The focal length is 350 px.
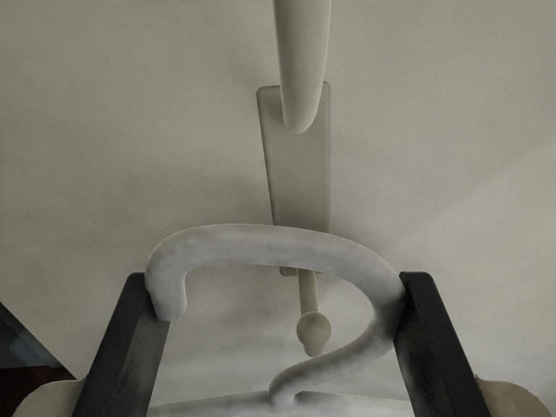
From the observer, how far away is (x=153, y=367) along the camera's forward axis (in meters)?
0.09

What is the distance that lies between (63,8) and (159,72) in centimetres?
2.1

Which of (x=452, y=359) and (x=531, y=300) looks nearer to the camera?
(x=452, y=359)

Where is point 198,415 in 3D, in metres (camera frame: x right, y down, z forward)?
(-0.030, 0.078, 0.134)

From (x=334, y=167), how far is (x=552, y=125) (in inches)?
2.19

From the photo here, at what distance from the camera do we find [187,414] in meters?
0.13

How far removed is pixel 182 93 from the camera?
0.273 ft

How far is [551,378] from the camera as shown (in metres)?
0.18

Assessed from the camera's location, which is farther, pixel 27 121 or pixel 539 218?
pixel 539 218

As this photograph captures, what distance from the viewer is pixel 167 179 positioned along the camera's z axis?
0.10 meters

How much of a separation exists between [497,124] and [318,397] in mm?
107

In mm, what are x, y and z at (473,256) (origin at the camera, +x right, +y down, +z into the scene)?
(67, 16, 121)

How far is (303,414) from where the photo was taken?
0.672 feet

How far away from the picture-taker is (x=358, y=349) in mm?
104

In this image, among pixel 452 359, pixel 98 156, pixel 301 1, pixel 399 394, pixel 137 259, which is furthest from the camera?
pixel 399 394

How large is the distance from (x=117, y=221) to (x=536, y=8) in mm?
117

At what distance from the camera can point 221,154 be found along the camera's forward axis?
94mm

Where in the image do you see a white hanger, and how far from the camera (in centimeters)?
(387, 299), 8.5 centimeters
